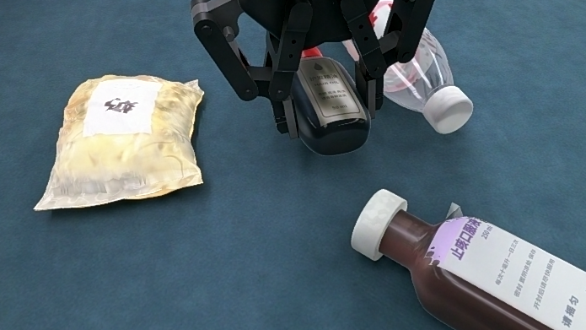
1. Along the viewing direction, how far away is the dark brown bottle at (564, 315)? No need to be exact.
About 22 cm
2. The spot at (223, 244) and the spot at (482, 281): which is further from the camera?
The spot at (223, 244)
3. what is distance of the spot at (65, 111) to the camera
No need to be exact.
About 34 cm
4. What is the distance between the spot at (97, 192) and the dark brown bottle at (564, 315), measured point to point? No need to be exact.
About 28 cm
